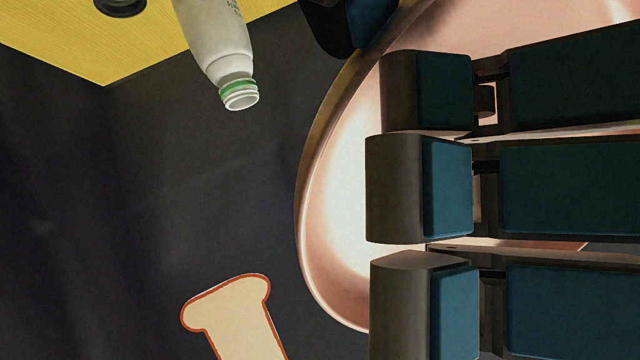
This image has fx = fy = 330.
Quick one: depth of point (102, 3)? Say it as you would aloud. four hundred eighteen millimetres
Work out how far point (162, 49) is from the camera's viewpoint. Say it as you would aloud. five hundred thirty-one millimetres
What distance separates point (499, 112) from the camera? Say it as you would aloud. one hundred six millimetres
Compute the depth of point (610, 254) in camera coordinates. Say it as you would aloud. ninety-two millimetres
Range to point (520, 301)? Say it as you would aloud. eighty-two millimetres
